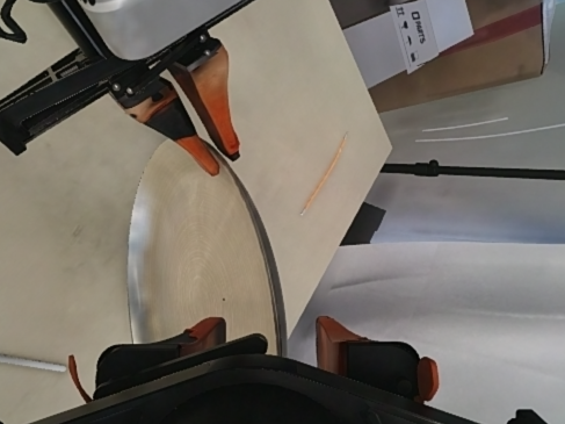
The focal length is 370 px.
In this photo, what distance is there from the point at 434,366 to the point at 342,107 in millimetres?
657

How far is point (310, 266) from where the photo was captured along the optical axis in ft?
2.158

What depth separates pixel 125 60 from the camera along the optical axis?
0.163 metres

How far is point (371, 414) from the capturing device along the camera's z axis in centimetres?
9.6

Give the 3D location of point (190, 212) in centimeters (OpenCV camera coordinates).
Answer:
(-7.4, 0.0, 30.4)

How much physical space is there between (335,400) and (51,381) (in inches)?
15.57

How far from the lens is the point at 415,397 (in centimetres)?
11.3

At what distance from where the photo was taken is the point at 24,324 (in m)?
0.359

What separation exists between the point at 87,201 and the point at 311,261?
382 mm

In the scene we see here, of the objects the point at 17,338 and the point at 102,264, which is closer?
the point at 17,338

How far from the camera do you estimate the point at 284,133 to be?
23.56 inches

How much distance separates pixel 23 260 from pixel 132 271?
9.7 centimetres

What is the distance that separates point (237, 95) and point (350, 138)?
0.939 feet

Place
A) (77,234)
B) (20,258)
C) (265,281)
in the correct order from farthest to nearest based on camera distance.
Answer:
(77,234)
(20,258)
(265,281)

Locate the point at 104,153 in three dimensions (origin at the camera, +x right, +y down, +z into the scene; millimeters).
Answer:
(-191, -63, 403)

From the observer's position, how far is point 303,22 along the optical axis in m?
0.619

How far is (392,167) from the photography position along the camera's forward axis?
889 mm

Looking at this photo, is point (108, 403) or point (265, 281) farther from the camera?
point (265, 281)

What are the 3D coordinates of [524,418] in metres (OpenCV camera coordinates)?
(0.069, 0.059, 0.107)

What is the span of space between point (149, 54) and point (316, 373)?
0.349ft

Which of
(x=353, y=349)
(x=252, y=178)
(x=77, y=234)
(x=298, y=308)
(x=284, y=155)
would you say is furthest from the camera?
(x=298, y=308)

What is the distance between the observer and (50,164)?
368 millimetres

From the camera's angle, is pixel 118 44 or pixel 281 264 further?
pixel 281 264
